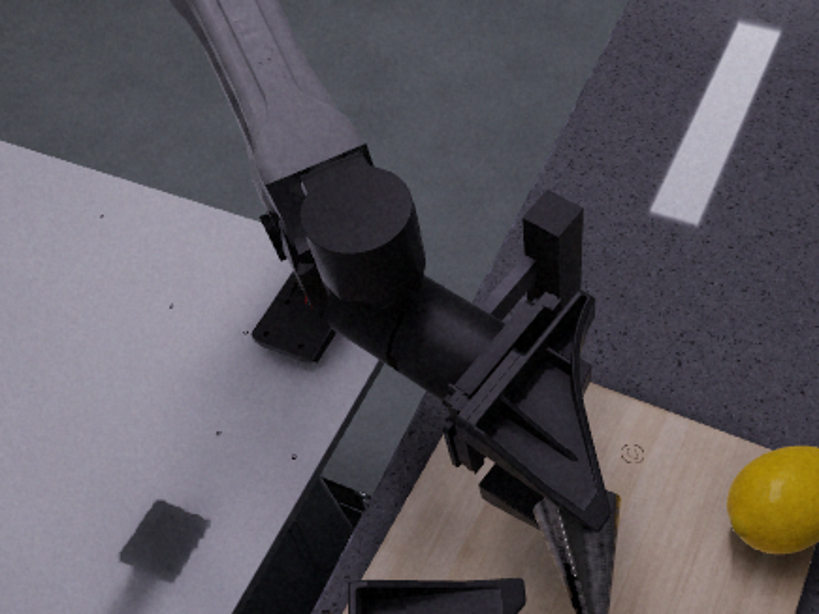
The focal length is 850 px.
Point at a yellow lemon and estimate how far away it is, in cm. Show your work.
Position in the image: (786, 492)
Endpoints: (789, 446), (789, 553)
Apparent size = 553 − 446 = 107 px
Actual size ≈ 6.8 cm
Depth = focal length × actual size ÷ apparent size = 850 × 6.8 ÷ 107 = 54.0 cm
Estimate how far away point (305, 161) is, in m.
0.51
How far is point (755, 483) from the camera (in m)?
0.54
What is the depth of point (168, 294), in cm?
88.8
